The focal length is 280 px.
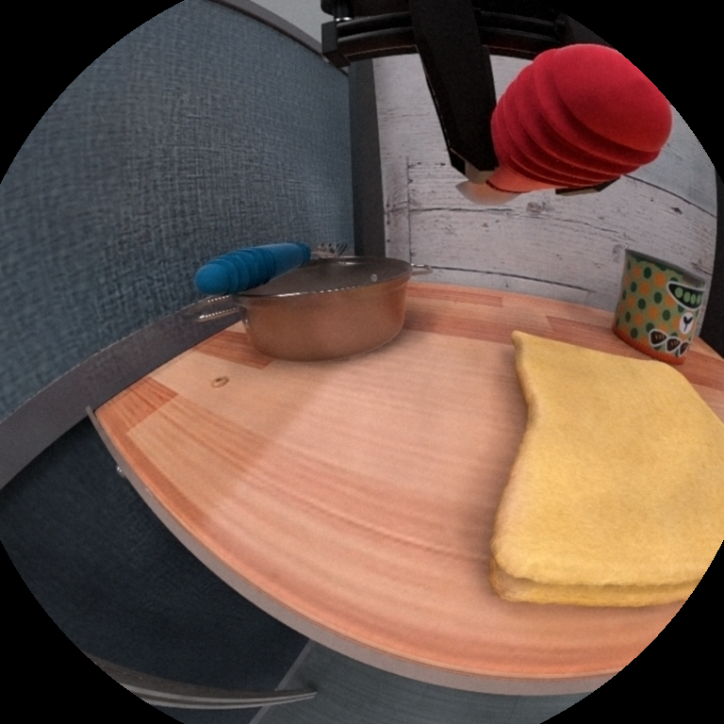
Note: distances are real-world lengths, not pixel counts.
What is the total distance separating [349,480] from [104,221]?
0.162 metres

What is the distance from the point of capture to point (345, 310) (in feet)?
0.362

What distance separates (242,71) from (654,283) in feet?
1.034

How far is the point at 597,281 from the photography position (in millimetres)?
173

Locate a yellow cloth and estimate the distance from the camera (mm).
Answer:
[626,506], 33 mm

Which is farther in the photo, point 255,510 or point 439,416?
point 439,416

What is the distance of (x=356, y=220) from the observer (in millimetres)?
202

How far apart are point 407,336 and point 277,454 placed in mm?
93

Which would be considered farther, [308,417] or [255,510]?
[308,417]

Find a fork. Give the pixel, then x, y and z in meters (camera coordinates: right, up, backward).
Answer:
(229, 266), at (-0.050, 0.036, -0.093)

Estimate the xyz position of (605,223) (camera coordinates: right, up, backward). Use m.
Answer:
(0.203, 0.115, -0.147)

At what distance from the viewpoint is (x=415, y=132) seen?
0.183 metres

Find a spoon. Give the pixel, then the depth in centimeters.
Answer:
(540, 139), 2.2 centimeters

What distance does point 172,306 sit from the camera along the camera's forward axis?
5.37 inches

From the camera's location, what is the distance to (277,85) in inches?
5.77

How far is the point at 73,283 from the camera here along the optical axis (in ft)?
0.250

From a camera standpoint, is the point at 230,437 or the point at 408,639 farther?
the point at 230,437

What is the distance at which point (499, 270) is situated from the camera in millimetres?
214

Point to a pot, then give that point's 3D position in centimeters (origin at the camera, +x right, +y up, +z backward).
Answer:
[337,312], at (-1.0, 2.0, -11.0)

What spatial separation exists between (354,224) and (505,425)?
188 millimetres

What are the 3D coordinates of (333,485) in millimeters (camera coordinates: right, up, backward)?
(-7, -32, -66)
